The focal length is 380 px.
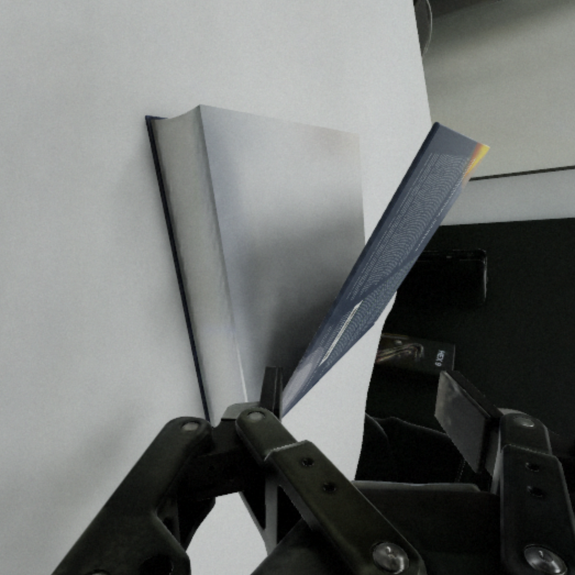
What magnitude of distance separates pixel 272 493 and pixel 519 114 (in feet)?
5.772

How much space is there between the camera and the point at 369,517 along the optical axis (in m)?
0.069

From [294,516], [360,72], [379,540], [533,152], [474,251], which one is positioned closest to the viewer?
[379,540]

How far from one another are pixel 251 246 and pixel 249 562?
27.0cm

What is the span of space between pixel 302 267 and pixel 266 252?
0.051m

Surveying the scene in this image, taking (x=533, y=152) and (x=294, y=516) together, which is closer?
(x=294, y=516)

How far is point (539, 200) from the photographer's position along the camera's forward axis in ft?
3.713

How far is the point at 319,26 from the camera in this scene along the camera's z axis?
40.4 cm

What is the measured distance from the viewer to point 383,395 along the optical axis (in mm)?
904

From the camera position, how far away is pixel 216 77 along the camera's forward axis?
0.271 m

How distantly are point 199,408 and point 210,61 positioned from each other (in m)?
0.238

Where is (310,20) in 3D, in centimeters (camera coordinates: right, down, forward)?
(2.2, -26.0, 38.8)

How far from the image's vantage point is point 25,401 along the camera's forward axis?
0.165 meters

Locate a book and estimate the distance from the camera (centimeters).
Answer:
[276, 181], 26.0 centimeters

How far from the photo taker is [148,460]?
3.53 inches

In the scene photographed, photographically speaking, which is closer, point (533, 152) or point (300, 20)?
point (300, 20)

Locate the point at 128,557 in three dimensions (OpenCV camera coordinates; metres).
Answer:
(-0.028, 0.048, 0.064)

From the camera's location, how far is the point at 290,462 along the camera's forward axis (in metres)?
0.084
